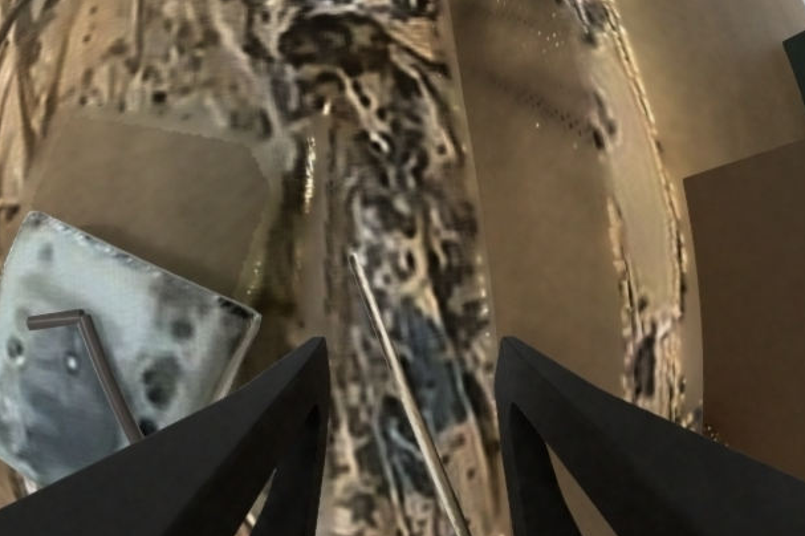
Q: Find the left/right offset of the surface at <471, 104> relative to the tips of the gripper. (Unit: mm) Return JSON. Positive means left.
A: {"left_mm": -25}
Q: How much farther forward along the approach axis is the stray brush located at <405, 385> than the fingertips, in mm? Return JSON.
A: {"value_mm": 36}
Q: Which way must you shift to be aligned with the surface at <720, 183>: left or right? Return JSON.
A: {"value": "right"}
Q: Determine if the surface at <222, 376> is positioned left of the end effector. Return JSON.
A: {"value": true}
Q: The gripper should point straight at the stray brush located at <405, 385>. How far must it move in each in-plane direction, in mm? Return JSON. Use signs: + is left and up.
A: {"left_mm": 1, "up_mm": -41}
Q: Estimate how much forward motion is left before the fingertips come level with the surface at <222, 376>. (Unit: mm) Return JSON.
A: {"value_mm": 11}
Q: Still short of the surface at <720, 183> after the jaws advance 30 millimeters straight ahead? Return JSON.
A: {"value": false}
